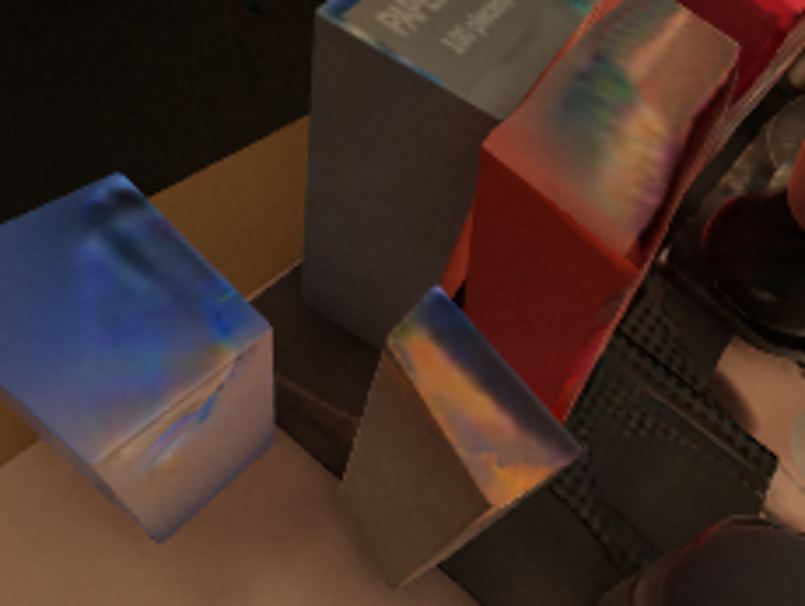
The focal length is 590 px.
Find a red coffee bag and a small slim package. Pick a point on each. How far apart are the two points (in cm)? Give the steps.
Red coffee bag: pixel (593, 197), depth ≈ 12.4 cm
Small slim package: pixel (453, 432), depth ≈ 12.5 cm
Difference in the image plane ≈ 5.7 cm
Depth difference = 12.5 - 12.4 = 0.1 cm
Distance = sqrt(difference in the image plane^2 + depth difference^2) = sqrt(5.7^2 + 0.1^2) = 5.7 cm
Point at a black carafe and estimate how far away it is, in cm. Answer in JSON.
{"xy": [799, 271], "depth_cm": 31.2}
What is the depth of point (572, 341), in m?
0.151
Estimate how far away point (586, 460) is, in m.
0.279
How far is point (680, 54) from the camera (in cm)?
16.8
